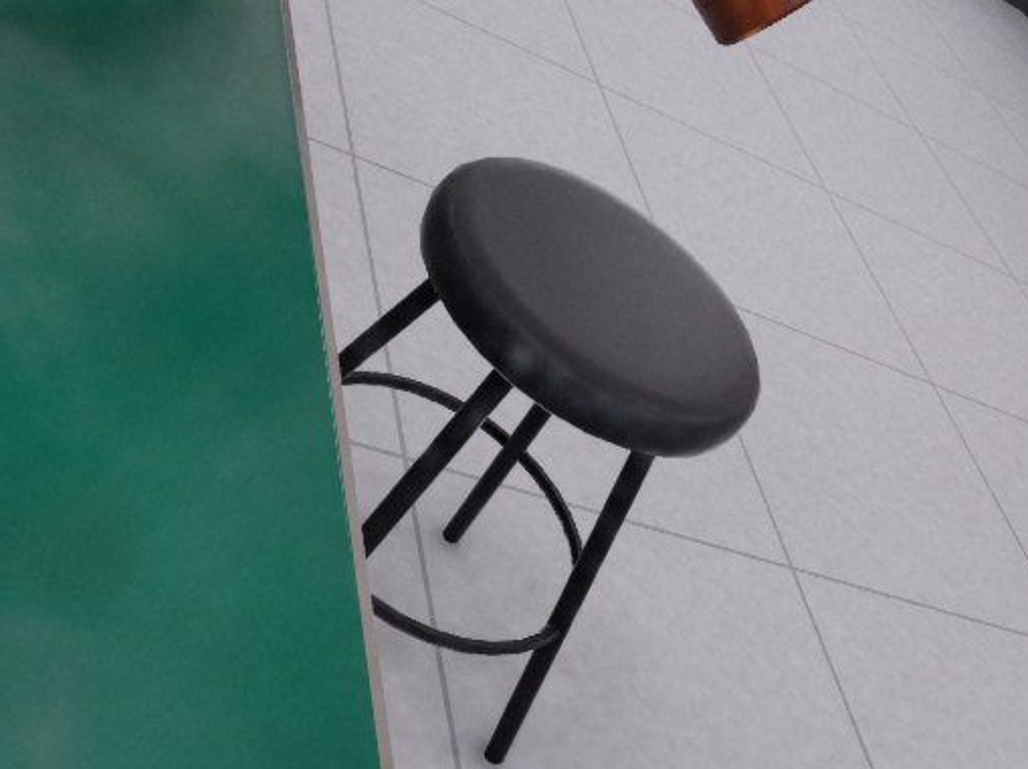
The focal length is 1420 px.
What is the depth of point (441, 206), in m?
1.100
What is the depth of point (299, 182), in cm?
42.6
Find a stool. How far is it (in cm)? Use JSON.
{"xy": [558, 261], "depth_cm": 112.4}
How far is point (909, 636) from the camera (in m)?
1.964
